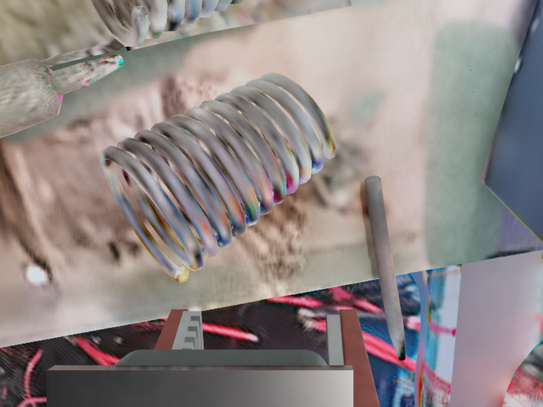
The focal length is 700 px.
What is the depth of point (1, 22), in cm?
21.4
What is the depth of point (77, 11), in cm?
21.7
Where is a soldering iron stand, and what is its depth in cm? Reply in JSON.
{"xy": [222, 157], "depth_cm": 17.9}
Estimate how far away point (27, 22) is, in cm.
21.5
